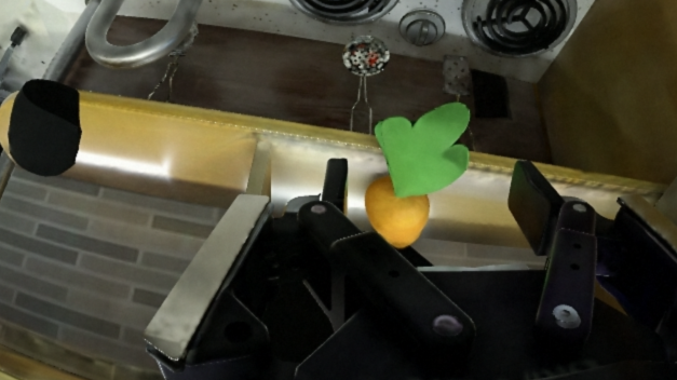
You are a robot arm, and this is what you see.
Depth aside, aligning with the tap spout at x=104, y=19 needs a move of 9.4 inches left and 2.3 inches up.
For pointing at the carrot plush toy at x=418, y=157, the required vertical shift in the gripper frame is down.
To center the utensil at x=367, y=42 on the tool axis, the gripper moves 0.8 inches left and 0.4 inches up.
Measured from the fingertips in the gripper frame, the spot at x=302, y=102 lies 3.5 inches left, 2.1 inches down and 11.1 inches forward.
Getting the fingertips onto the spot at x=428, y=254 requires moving 1.3 inches right, 5.8 inches down and 5.5 inches forward.
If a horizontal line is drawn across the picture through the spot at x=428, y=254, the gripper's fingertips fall above it.
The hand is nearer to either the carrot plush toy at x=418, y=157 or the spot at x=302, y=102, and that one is the carrot plush toy.
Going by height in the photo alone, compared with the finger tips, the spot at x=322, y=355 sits lower.
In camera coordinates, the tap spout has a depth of 11.8 inches.
